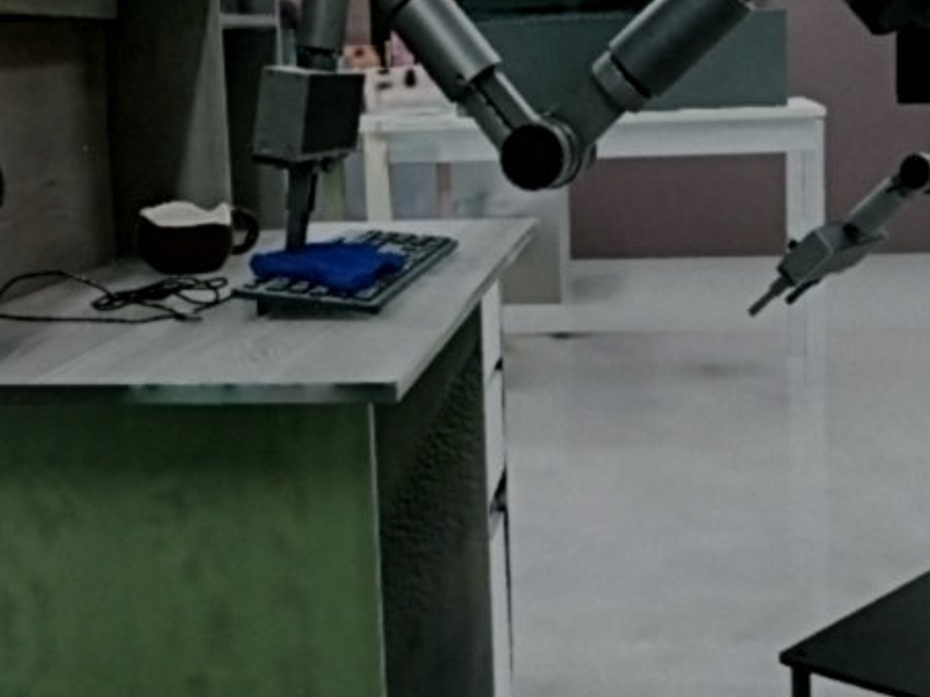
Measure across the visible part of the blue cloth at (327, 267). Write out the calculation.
Physical size ≈ 14.1 cm
Opposite edges: (251, 267), (402, 267)
Apparent size = 402 − 251 = 151 px
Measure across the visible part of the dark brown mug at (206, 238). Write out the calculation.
Physical size ≈ 14.1 cm
Opposite edges: (134, 238), (257, 238)
Apparent size = 257 − 134 = 123 px
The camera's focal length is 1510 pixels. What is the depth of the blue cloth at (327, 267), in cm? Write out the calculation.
Distance from the camera = focal length × physical size / apparent size = 1510 × 14.1 / 151 = 141.0 cm
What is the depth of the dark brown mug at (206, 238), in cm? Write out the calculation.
Distance from the camera = focal length × physical size / apparent size = 1510 × 14.1 / 123 = 173.1 cm
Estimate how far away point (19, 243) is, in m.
1.537
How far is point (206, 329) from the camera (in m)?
1.272
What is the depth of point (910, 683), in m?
1.462
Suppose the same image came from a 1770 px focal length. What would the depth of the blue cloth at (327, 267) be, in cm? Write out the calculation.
Distance from the camera = focal length × physical size / apparent size = 1770 × 14.1 / 151 = 165.3 cm
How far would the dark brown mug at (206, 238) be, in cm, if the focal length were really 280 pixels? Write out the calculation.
Distance from the camera = focal length × physical size / apparent size = 280 × 14.1 / 123 = 32.1 cm
